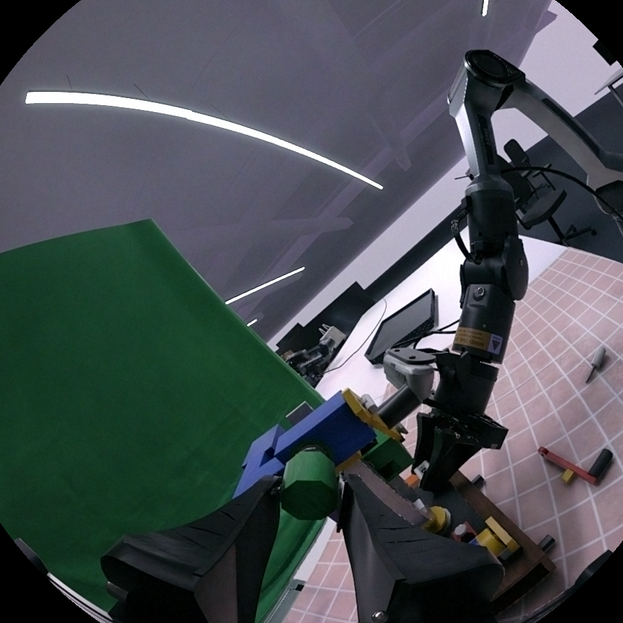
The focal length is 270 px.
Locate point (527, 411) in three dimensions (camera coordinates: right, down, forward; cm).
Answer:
(30.0, 14.2, 26.6)

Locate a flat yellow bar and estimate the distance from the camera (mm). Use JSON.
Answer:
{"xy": [402, 408], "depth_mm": 137}

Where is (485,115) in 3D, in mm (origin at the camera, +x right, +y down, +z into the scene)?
(192, -217, 193)

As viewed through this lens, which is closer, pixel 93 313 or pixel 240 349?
pixel 93 313

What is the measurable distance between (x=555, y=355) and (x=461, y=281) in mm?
248

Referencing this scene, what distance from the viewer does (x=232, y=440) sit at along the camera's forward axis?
433mm

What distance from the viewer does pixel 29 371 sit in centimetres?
24.9

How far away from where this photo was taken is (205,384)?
0.472 metres

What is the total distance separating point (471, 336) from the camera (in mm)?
215

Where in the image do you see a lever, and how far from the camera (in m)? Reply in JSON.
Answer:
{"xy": [567, 465], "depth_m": 0.145}

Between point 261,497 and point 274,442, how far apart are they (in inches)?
3.83

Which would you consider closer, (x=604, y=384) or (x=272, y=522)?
(x=272, y=522)

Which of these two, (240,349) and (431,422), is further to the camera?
(240,349)

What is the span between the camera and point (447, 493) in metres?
0.198

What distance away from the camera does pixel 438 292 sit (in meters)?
1.188

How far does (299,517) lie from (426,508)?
0.166 metres

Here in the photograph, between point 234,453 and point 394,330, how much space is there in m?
0.908

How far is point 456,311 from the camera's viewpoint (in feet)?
2.645

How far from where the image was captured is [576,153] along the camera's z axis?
0.623 ft
